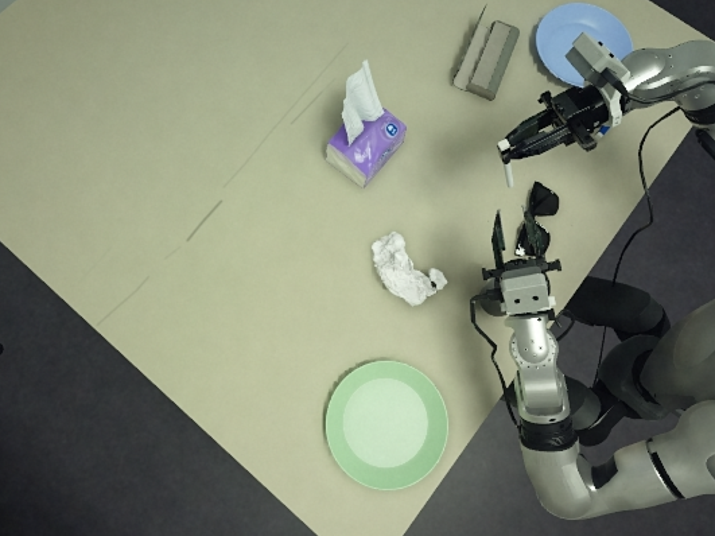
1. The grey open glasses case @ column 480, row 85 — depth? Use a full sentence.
Measured from the camera, the grey open glasses case @ column 480, row 85 is 86.6 cm away.
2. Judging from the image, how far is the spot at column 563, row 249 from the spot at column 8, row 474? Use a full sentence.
The estimated distance from the spot at column 8, row 474 to the spot at column 563, row 249 is 164.6 cm.
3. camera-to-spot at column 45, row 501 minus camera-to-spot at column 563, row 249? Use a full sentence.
The difference in camera distance, the spot at column 45, row 501 minus the spot at column 563, row 249, is 58.2 cm.
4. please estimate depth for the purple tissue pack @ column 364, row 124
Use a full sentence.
The z-distance from the camera to the purple tissue pack @ column 364, row 124 is 79.5 cm.
